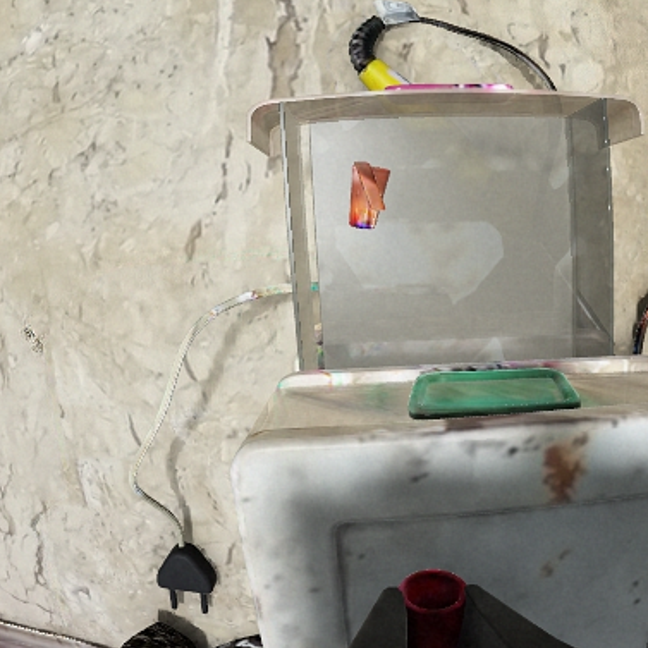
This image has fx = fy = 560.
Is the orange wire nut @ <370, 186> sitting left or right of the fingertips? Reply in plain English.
Relative to my fingers, the orange wire nut @ <370, 186> is on my left.
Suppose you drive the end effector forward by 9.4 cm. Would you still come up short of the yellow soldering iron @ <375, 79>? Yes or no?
yes
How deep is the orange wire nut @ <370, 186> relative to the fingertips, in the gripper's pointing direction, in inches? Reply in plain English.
For the fingertips to be even with the orange wire nut @ <370, 186>, the arm must advance 4.1 in.
